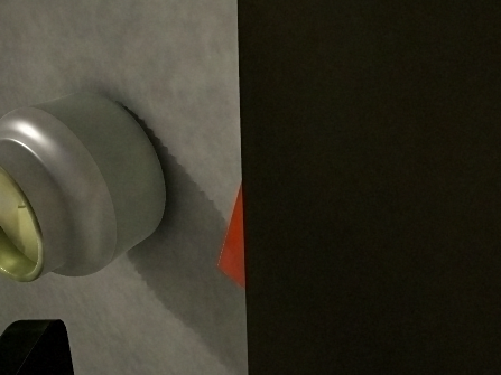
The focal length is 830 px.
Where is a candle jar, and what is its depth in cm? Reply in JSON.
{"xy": [58, 165], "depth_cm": 33.5}
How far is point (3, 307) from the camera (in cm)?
51.5
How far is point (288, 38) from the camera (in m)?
0.18
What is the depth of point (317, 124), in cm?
18.8
